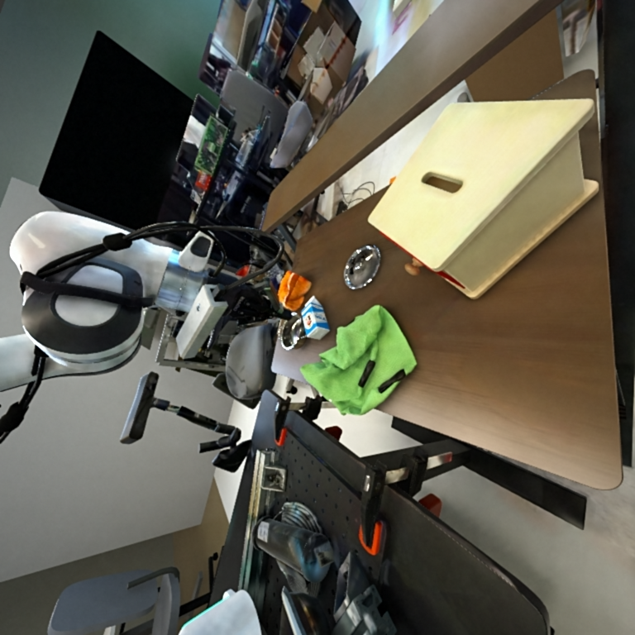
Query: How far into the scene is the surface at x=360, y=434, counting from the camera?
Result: 1.190 m.
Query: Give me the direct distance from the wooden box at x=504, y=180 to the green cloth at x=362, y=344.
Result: 0.270 m.
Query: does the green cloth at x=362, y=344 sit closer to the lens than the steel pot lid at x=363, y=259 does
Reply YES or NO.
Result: YES.
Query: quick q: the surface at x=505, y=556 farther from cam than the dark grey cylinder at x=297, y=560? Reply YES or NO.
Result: YES.
